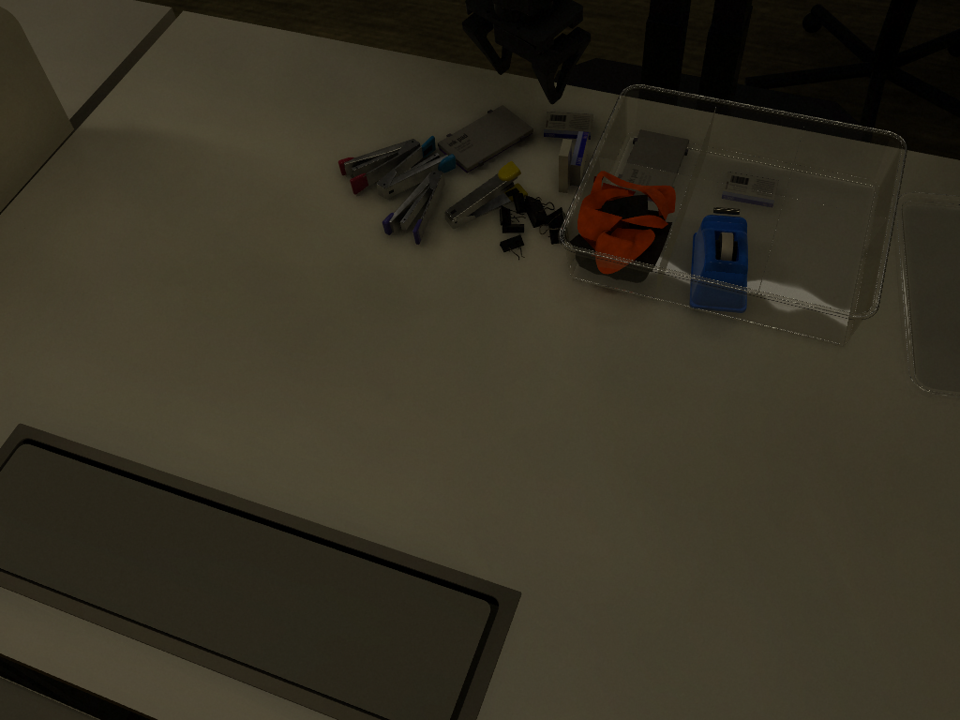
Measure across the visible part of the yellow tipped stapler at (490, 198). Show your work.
Real size ≈ 8.2 cm
Edge pixels: (452, 228), (513, 182)
Size in the image = √((513 - 452)² + (228 - 182)²) = 76 px
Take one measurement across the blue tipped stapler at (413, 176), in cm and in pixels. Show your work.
Real size ≈ 7.6 cm
Edge pixels: (388, 198), (439, 155)
Size in the image = √((439 - 388)² + (198 - 155)²) = 67 px
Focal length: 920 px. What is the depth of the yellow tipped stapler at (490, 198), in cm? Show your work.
Depth = focal length × real size / size in the image = 920 × 8.2 / 76 = 99.3 cm
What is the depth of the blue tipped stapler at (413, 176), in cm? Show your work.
Depth = focal length × real size / size in the image = 920 × 7.6 / 67 = 104.4 cm
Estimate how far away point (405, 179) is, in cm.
99.7
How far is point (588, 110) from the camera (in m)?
1.069
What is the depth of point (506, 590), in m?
0.744
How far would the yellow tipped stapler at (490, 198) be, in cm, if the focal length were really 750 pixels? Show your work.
Depth = focal length × real size / size in the image = 750 × 8.2 / 76 = 80.9 cm
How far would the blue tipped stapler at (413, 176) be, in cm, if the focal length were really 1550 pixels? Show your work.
Depth = focal length × real size / size in the image = 1550 × 7.6 / 67 = 175.8 cm
